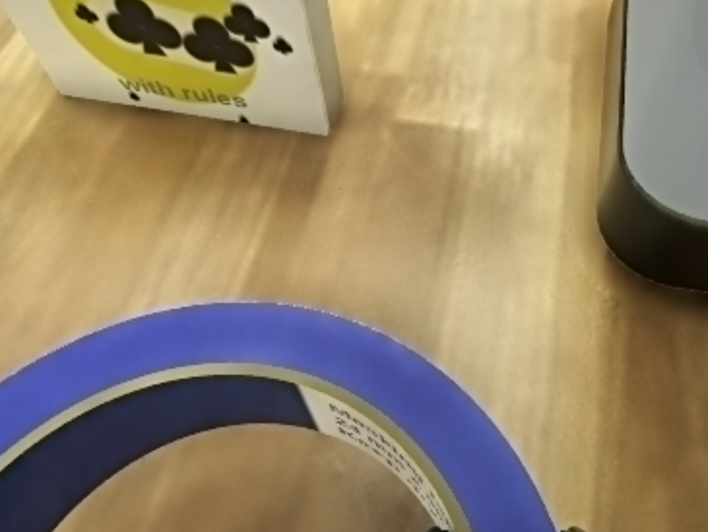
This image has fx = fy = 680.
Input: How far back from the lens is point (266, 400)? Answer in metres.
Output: 0.12 metres
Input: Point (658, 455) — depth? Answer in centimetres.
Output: 15 centimetres
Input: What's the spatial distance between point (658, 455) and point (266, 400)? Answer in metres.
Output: 0.09 metres
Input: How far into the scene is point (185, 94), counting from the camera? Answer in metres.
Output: 0.21 metres
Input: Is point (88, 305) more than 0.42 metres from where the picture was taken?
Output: no
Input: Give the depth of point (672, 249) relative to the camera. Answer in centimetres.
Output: 15 centimetres
